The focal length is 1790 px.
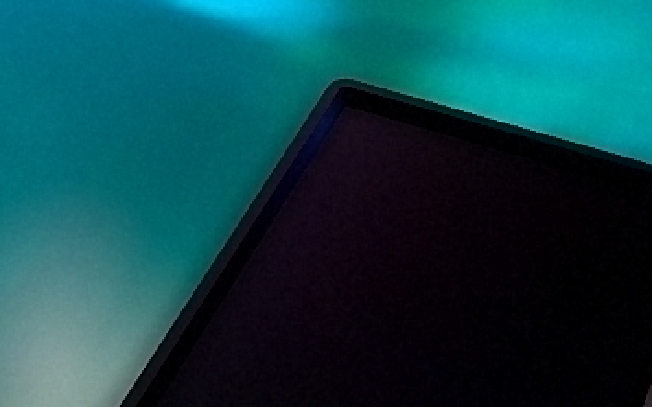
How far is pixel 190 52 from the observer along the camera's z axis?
30.13 inches

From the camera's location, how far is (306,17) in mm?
787

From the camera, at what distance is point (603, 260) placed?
0.68 metres

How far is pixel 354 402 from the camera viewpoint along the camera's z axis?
61.8cm

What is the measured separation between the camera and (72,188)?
69.9cm

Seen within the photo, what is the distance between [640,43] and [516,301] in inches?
7.03

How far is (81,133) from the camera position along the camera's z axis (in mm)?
723

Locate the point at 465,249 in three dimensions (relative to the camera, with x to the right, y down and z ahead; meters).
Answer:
(0.052, 0.017, 0.676)

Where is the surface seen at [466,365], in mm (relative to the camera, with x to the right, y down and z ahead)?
(50, 57, 633)

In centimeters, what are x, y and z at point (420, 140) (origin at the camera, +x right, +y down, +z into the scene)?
(3.8, -2.5, 72.2)

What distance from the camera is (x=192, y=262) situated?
0.67m

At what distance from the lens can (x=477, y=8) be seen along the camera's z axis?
0.80 m

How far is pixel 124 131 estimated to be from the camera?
72.5cm
